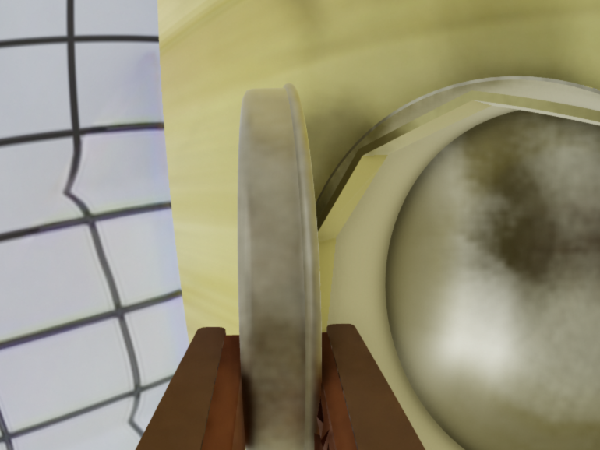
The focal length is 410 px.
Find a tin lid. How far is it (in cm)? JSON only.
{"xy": [266, 118], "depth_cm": 6.1}
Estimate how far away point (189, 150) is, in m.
0.20
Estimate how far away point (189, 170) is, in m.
0.20
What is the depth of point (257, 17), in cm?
13.5
